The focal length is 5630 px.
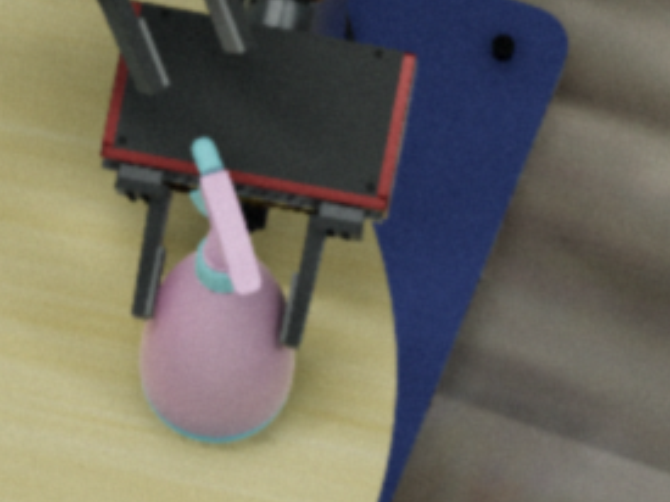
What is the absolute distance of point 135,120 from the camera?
288.2 cm

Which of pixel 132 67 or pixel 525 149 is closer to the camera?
pixel 132 67

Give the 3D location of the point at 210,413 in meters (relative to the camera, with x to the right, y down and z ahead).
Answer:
(-0.064, 0.084, 2.915)

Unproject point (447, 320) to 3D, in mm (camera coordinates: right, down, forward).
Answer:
(75, 46, 3769)

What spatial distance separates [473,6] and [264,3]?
39.53 inches

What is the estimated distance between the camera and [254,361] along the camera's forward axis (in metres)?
2.887

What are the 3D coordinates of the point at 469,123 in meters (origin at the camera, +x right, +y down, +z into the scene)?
(0.091, -0.087, 3.841)

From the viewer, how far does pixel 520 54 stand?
12.690ft

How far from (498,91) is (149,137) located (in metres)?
0.996

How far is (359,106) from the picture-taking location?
2879 millimetres

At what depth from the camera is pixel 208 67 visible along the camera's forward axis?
9.459ft

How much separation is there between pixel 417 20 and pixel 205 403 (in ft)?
3.299

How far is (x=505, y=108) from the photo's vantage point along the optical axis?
3.847 meters

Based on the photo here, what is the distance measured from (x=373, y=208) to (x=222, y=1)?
0.158 metres

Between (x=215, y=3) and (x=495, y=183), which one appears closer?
(x=215, y=3)

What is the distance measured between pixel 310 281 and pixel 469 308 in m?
0.917

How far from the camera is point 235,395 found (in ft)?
9.524

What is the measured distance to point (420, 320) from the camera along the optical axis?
3768mm

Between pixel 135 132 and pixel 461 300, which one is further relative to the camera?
pixel 461 300

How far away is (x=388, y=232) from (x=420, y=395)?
0.124 metres

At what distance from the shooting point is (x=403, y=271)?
378.5 centimetres
